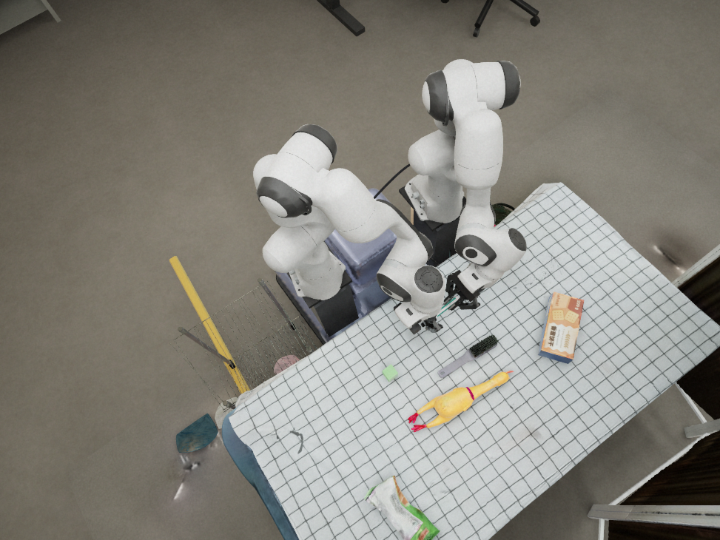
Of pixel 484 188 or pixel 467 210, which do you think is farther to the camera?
pixel 467 210

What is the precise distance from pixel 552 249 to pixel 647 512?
847mm

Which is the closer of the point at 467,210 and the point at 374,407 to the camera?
the point at 467,210

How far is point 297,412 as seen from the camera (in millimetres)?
1515

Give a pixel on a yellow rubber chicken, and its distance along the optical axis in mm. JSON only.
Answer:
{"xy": [444, 405], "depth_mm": 1424}

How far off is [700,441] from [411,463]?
1.157 m

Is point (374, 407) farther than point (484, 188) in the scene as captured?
Yes

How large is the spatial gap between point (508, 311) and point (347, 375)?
551mm

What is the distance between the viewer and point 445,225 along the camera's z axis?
173.8 cm

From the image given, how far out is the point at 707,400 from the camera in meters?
1.827

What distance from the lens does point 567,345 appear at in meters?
1.480

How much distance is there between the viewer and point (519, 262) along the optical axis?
5.423 feet

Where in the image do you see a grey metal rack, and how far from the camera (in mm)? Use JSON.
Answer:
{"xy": [261, 282], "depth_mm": 1859}

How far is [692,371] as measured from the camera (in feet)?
5.938

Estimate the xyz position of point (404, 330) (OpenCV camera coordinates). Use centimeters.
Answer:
(14.2, 19.3, 159.1)

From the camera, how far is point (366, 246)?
1.693 m

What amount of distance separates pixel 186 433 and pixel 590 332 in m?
1.717

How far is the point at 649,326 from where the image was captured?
5.024 ft

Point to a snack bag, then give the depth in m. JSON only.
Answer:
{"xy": [405, 522], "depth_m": 1.314}

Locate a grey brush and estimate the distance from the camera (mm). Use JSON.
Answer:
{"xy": [486, 342], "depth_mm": 1522}

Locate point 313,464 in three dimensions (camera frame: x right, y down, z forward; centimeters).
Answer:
(-13.6, 56.8, 145.1)
